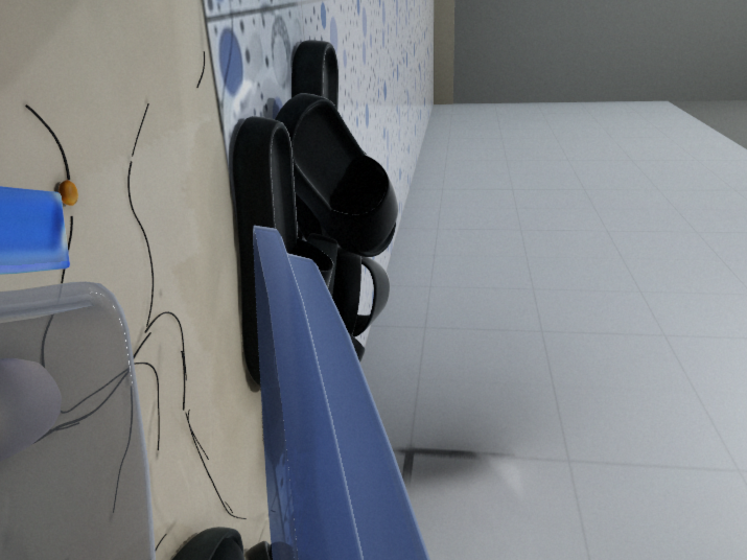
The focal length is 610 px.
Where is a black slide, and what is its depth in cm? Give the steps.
Pixel: (324, 141)
Opposite edges: (303, 201), (364, 153)
Size in the image = sqrt((364 - 303)^2 + (201 - 153)^2) = 78 px
Actual size ≈ 8.6 cm
Distance from the camera = focal length * actual size / size in the image = 610 * 8.6 / 78 = 67.3 cm
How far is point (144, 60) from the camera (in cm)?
37.8
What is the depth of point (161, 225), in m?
0.405
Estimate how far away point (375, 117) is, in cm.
135.6
